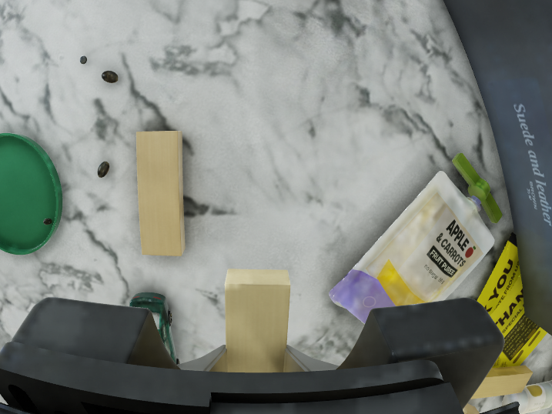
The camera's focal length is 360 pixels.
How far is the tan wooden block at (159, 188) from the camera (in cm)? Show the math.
True span: about 7.4 cm
Edge pixels: (158, 130), (162, 255)
Span in the image = sqrt((162 - 158)^2 + (255 - 130)^2) = 125 px
Depth = focal length * true span / span in the image = 360 * 7.4 / 125 = 21.3 cm
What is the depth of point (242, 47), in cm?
21.0
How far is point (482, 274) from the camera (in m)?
0.231
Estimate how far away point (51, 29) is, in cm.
20.4
